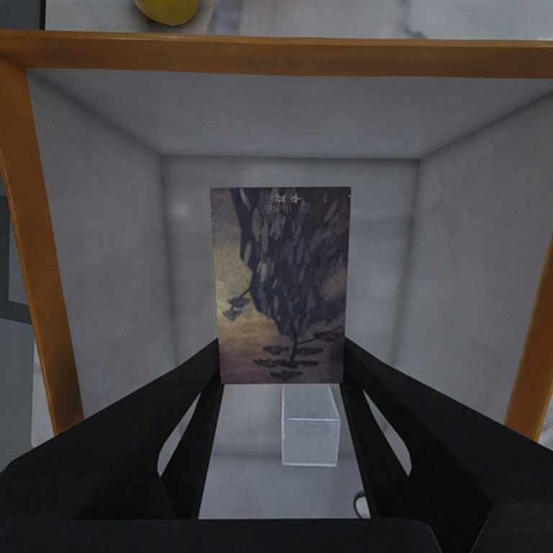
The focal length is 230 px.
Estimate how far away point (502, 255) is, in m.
0.110
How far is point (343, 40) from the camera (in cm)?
6.9
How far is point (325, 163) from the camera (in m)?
0.176
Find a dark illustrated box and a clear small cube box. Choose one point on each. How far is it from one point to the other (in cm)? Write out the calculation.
Dark illustrated box: pixel (298, 266), depth ≈ 9.1 cm
Clear small cube box: pixel (313, 411), depth ≈ 18.1 cm
Gap across the image ≈ 11.2 cm
Depth gap = 18.1 - 9.1 = 9.0 cm
Straight-line distance = √(gap across the image² + depth gap²) = √(11.2² + 9.0²) = 14.4 cm
